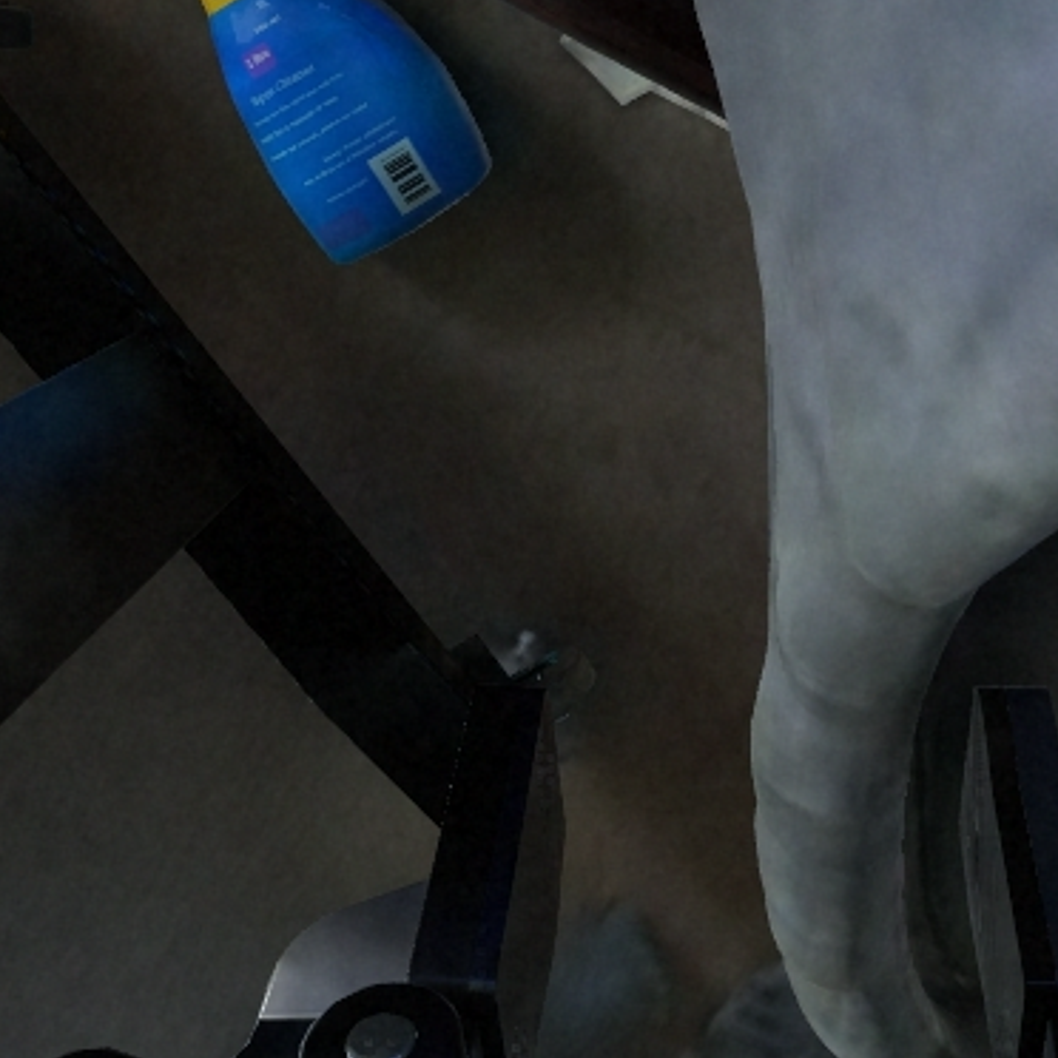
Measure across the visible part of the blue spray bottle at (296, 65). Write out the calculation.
Real size ~ 10.3 cm
Edge pixels: (233, 100), (394, 11)
Size in pixels = sqrt((394 - 233)**2 + (100 - 11)**2) = 184 px
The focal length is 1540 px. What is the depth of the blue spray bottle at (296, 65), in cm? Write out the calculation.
Distance from the camera = focal length * real size / size in pixels = 1540 * 10.3 / 184 = 86.2 cm
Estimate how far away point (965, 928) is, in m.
0.197
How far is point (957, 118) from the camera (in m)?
0.118
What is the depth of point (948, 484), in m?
0.126
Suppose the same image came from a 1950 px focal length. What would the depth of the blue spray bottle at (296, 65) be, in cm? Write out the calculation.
Distance from the camera = focal length * real size / size in pixels = 1950 * 10.3 / 184 = 109.2 cm
